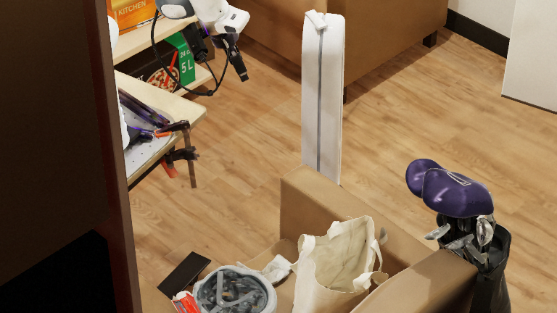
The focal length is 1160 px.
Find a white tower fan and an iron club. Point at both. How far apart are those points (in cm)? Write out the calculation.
White tower fan: pixel (330, 40), depth ≈ 346.2 cm
Iron club: pixel (457, 245), depth ≈ 301.0 cm
Difference in the image plane ≈ 65.5 cm
Depth difference = 346.2 - 301.0 = 45.2 cm
Distance = √(difference in the image plane² + depth difference²) = √(65.5² + 45.2²) = 79.6 cm
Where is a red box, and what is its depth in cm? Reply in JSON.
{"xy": [185, 305], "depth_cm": 305.0}
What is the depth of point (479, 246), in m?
3.181
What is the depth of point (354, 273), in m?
3.382
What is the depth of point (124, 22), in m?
4.471
